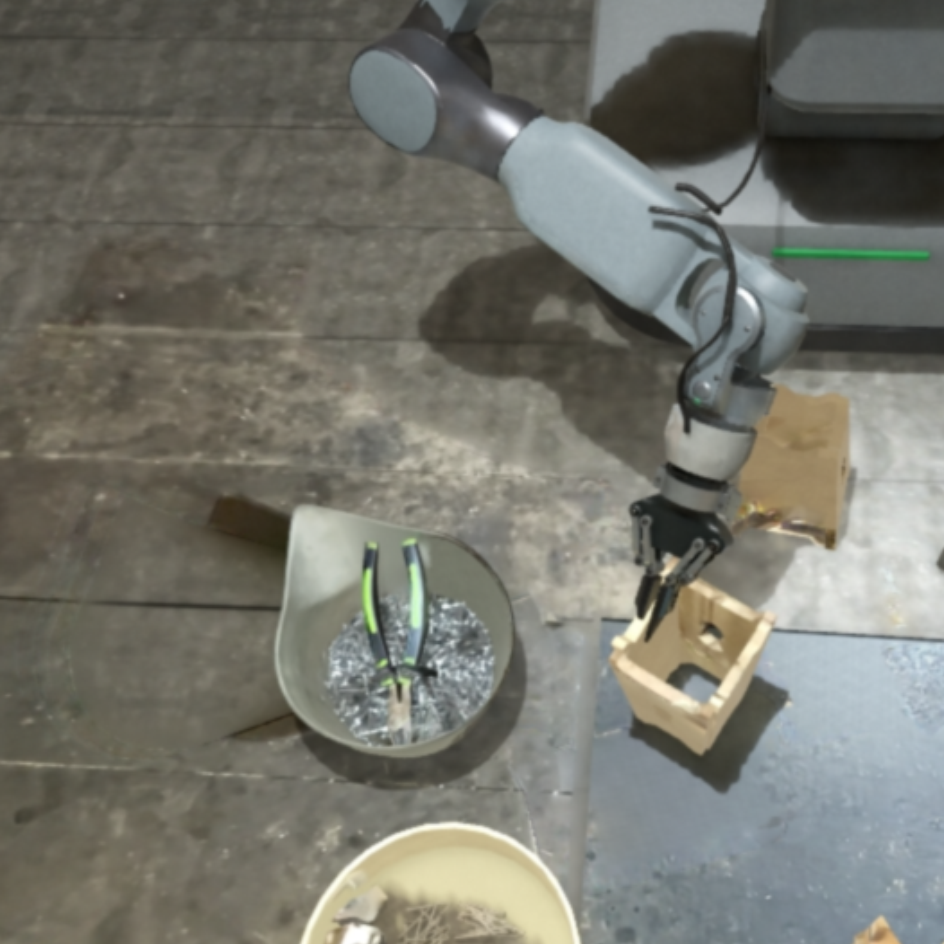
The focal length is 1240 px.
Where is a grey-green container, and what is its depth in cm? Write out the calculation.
Location: (309, 584)
Edge pixels: (279, 615), (511, 665)
Span in the image = √((511 − 279)² + (665 − 615)²) = 237 px
Real span ≈ 22.8 cm
Distance from the camera = focal length × real span / span in the image = 1240 × 22.8 / 237 = 119.3 cm
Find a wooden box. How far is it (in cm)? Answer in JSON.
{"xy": [636, 661], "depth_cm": 110.9}
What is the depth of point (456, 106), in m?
1.030
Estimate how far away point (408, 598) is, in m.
1.285
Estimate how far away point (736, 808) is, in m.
1.163
